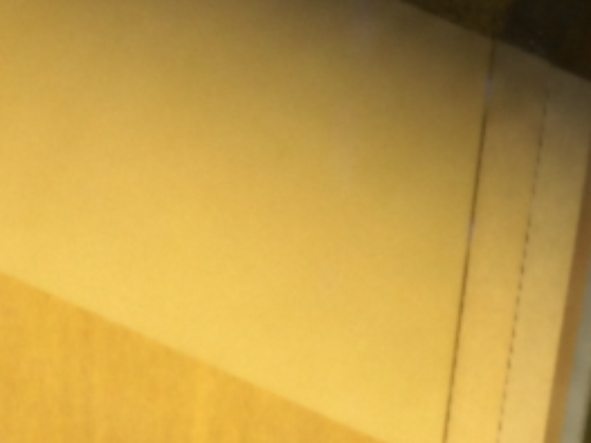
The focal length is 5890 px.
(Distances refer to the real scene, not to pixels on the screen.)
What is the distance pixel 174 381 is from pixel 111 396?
0.269 feet

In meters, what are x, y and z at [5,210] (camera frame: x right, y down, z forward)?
(-0.182, -0.007, 3.690)

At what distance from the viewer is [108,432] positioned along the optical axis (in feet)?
13.724

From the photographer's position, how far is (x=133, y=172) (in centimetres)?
356.8

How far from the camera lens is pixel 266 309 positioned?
11.937 feet

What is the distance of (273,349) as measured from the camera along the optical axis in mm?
3680

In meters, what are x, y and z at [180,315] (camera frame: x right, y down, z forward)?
(-0.072, 0.059, 3.700)

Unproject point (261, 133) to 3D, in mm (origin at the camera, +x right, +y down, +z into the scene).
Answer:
(-20, -51, 3454)

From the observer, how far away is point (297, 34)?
131.39 inches

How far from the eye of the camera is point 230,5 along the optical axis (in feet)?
10.974

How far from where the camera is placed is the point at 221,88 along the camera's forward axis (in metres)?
3.431

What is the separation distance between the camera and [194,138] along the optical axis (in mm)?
3497

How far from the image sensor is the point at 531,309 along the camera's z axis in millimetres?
3481
